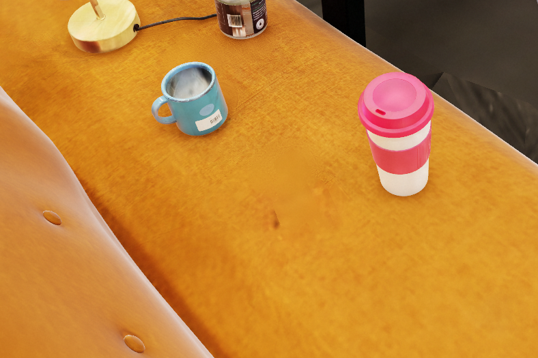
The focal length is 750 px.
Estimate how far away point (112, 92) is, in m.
1.25
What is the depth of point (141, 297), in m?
0.81
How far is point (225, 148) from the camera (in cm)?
113.5
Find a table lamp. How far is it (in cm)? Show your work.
Position in the image: (97, 30)
Edges: (71, 38), (134, 6)
Size in the image = sqrt((134 - 71)**2 + (38 - 6)**2) = 71 px
Physical size ~ 12.1 cm
Depth = focal length * physical size / size in the image = 750 * 12.1 / 71 = 127.8 cm
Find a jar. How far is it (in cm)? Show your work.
Position in the image: (244, 14)
Edges: (217, 14), (266, 8)
Size in the image = sqrt((266 - 217)**2 + (14 - 8)**2) = 49 px
Physical size ~ 8.5 cm
Depth = focal length * physical size / size in the image = 750 * 8.5 / 49 = 130.1 cm
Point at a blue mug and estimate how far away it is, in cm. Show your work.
Position in the image: (187, 105)
Edges: (161, 84), (228, 112)
Size in the image = sqrt((228 - 161)**2 + (112 - 84)**2) = 73 px
Physical size ~ 11.1 cm
Depth = focal length * physical size / size in the image = 750 * 11.1 / 73 = 114.0 cm
